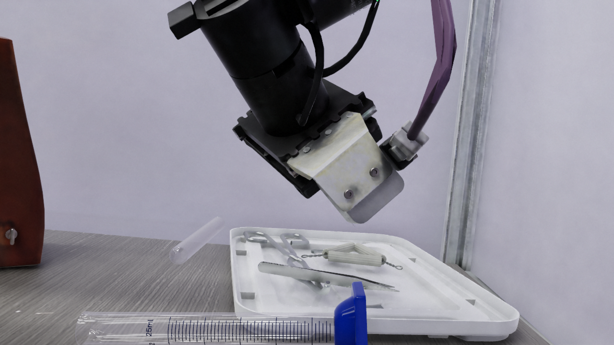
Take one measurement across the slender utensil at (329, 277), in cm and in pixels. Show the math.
Actual size ≈ 11.7 cm
Endpoints: (257, 266), (391, 288)
Size in pixels = √((391 - 257)² + (288 - 266)²) = 136 px
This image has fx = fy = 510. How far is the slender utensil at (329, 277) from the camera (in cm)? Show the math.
Depth = focal length × actual size / size in pixels = 510 × 11.7 / 136 = 43.9 cm
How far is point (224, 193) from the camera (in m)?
0.684
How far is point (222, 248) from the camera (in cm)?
57.2
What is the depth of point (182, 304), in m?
0.390
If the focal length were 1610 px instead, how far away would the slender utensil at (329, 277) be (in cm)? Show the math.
Depth = focal length × actual size / size in pixels = 1610 × 11.7 / 136 = 138.5 cm
